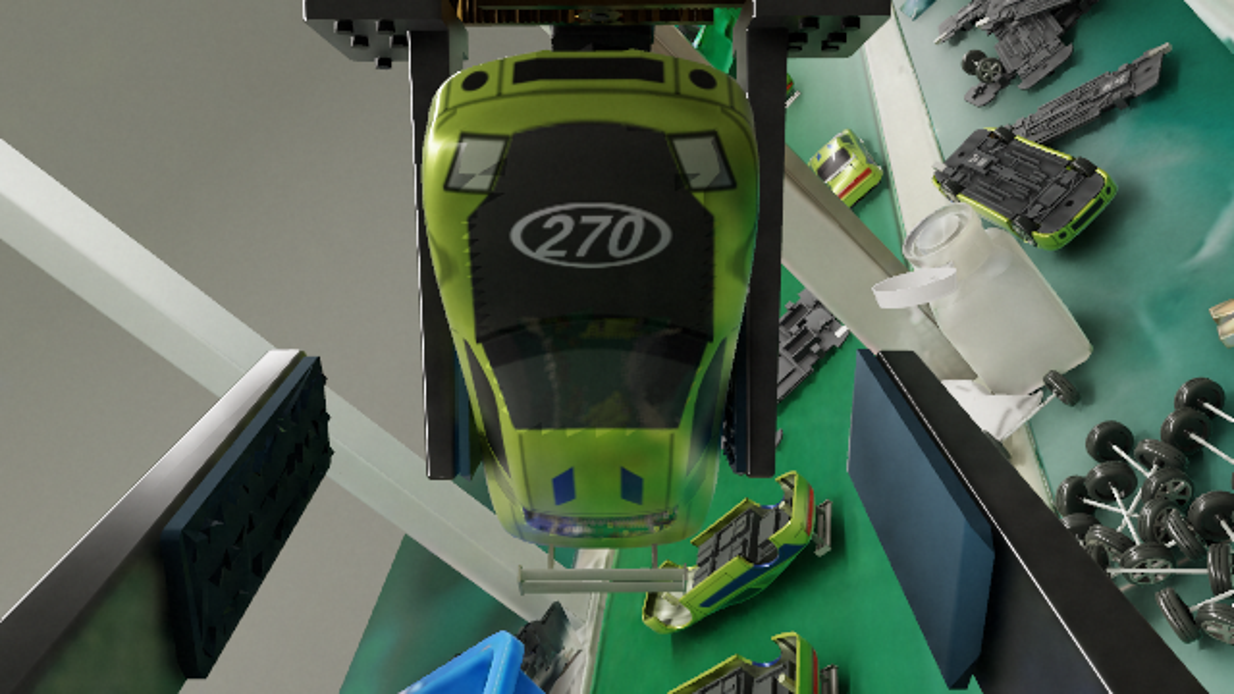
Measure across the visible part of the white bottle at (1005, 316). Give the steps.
True span ≈ 5.5 cm
Endpoints: (959, 352), (1048, 285)
Span in pixels = √((1048 − 959)² + (352 − 285)²) = 111 px
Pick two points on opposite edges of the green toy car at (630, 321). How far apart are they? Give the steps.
True span ≈ 5.2 cm
Endpoints: (447, 321), (742, 321)
Span in pixels = 742 − 447 = 295 px
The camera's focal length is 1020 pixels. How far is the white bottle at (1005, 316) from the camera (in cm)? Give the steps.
Depth = focal length × true span / span in pixels = 1020 × 5.5 / 111 = 50.5 cm
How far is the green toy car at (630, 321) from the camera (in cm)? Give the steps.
Depth = focal length × true span / span in pixels = 1020 × 5.2 / 295 = 18.0 cm
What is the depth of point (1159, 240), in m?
0.556
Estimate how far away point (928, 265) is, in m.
0.523
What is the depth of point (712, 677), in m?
0.560
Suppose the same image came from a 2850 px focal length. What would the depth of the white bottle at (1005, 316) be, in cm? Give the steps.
Depth = focal length × true span / span in pixels = 2850 × 5.5 / 111 = 141.2 cm
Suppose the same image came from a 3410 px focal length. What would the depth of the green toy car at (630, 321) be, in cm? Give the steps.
Depth = focal length × true span / span in pixels = 3410 × 5.2 / 295 = 60.1 cm
